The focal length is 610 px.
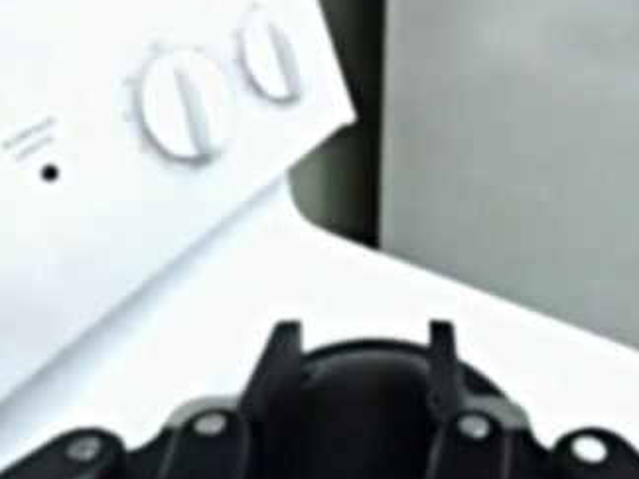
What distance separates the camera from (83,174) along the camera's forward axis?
279 mm

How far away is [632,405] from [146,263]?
0.974 feet

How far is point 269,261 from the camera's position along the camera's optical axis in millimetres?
482

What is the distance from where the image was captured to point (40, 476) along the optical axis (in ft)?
0.355

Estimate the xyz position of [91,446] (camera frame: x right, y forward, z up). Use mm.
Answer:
(-34, 113, -31)

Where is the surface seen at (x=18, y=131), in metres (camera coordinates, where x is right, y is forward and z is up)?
(-0.113, 0.257, 0.045)

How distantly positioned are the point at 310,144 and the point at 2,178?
0.179 m

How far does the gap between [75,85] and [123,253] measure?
0.249 ft

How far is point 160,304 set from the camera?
421mm

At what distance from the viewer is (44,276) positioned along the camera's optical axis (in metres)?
0.272

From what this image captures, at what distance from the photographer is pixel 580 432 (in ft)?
0.335

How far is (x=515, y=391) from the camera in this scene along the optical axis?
39.1 cm

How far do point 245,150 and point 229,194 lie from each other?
0.085ft

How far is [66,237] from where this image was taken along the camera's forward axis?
0.276m

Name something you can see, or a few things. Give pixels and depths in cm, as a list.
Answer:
- stove knob [184,81]: 29.3 cm
